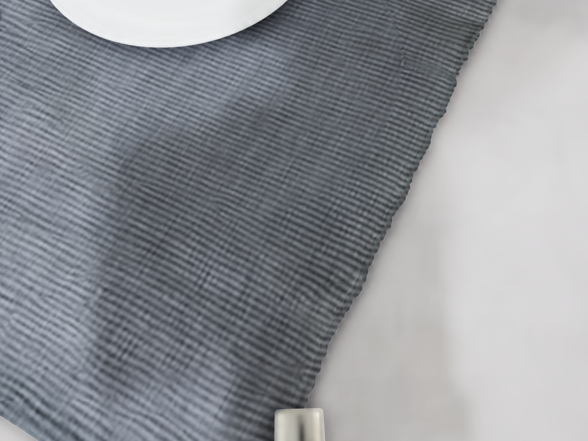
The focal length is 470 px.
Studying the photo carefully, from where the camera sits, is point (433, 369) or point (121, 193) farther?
point (121, 193)

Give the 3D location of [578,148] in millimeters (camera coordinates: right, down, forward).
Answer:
(121, -30, 201)

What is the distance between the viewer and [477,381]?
17.0 centimetres

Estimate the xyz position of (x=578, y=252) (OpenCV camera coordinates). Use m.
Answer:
(0.111, 0.012, 0.185)

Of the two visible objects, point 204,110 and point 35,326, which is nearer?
point 35,326

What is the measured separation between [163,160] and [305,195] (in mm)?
63

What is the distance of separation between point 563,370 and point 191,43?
197mm

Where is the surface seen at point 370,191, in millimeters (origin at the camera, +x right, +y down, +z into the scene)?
(32, -12, 194)

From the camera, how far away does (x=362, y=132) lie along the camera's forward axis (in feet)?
0.669

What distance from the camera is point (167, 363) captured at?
173 mm

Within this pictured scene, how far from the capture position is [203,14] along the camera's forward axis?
0.217 m

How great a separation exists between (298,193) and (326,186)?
0.040ft

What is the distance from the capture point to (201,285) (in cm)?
18.2

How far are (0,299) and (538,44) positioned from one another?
25.6cm

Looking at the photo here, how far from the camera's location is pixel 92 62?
0.728 feet

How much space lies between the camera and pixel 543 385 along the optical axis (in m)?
0.168

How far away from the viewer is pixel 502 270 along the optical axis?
0.184 metres

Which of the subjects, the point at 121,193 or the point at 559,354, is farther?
the point at 121,193

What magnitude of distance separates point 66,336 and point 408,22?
7.91 inches

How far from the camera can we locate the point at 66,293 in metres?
0.183
